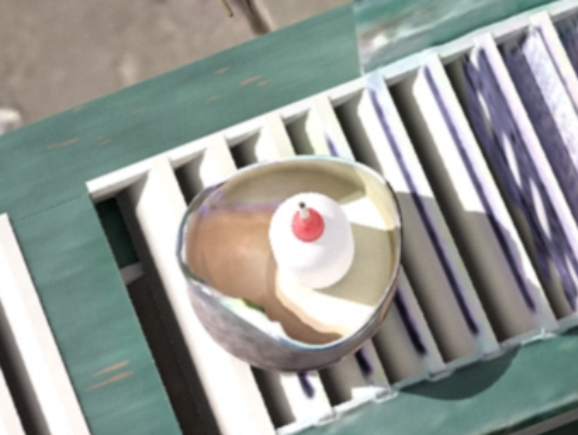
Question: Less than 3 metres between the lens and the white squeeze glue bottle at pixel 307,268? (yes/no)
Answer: Yes.

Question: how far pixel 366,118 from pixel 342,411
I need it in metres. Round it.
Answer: 0.2

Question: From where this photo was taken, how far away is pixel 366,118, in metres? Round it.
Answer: 2.6

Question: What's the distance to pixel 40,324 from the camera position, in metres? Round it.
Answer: 2.5

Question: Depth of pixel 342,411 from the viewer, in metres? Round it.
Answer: 2.5

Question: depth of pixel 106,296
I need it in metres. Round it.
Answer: 2.5

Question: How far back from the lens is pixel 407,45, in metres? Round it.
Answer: 2.6

